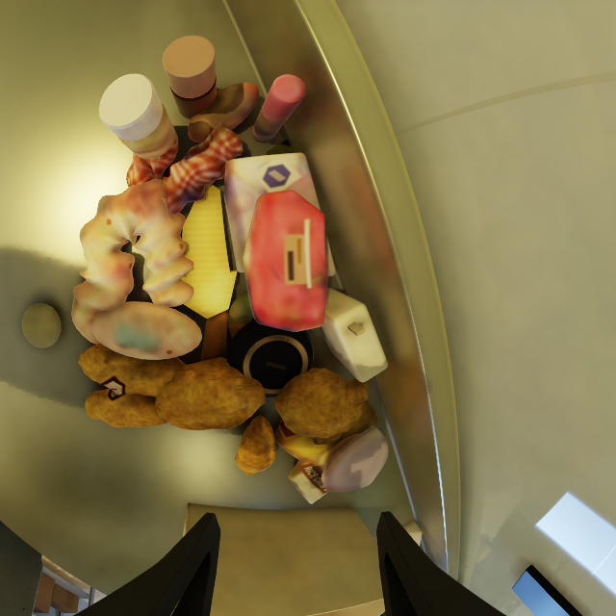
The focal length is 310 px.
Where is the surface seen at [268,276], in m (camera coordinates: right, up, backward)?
(-0.024, 0.019, -0.187)

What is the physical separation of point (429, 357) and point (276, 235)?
116 mm

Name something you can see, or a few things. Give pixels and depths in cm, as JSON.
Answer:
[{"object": "red gingham scrunchie", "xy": [182, 191], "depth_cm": 17.7}, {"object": "pink tube", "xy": [284, 105], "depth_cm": 13.0}, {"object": "golden-brown plush toy", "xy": [206, 393], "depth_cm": 20.1}, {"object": "black round disc", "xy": [259, 346], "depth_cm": 22.0}, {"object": "pink scrunchie", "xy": [147, 205], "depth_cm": 16.6}, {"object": "pink box", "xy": [301, 283], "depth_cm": 19.0}]

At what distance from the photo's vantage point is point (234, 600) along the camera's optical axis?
6.96 inches

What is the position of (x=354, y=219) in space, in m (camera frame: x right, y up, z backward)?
(0.027, 0.050, -0.172)

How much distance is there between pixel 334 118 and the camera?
132mm

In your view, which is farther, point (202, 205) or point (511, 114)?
point (202, 205)

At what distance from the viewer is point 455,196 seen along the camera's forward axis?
127 millimetres

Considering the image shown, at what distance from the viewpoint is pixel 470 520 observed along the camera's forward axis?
26.7 centimetres

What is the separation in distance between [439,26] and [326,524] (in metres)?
0.430

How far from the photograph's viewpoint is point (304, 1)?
97 mm

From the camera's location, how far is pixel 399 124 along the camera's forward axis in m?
0.135

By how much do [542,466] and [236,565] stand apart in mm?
268

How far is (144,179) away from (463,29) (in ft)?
0.620

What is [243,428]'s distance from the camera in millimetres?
265

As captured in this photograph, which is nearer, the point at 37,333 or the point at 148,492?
the point at 37,333

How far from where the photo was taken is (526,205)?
91 mm

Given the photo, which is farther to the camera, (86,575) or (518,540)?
(86,575)
